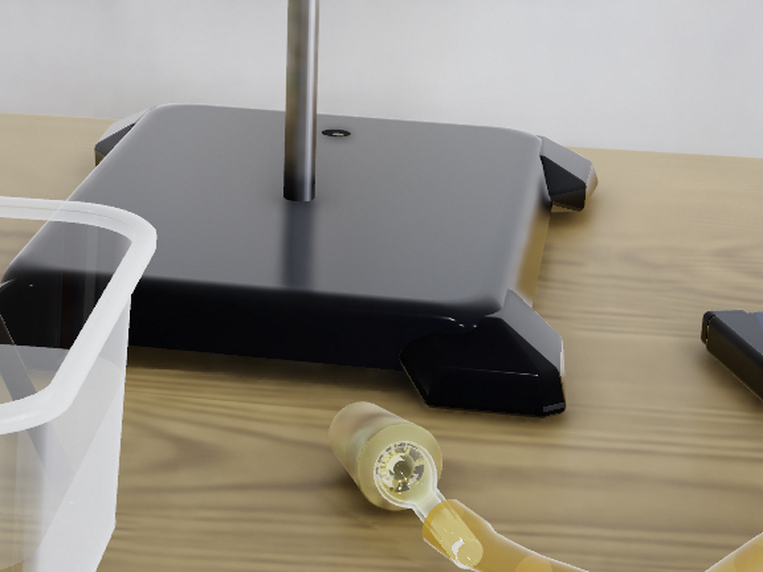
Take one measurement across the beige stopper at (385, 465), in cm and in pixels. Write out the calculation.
True size ≈ 1.9 cm
Opposite edges: (369, 500), (408, 421)
Size in pixels = √((408 − 369)² + (500 − 421)²) = 88 px
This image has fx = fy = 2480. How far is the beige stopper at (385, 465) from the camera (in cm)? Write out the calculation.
Depth = focal length × true size / size in pixels = 2480 × 1.9 / 88 = 53.5 cm
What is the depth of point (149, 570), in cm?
50.7
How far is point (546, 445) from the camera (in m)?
0.581
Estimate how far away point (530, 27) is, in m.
0.854
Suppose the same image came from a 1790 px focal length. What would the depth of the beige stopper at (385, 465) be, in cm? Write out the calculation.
Depth = focal length × true size / size in pixels = 1790 × 1.9 / 88 = 38.6 cm
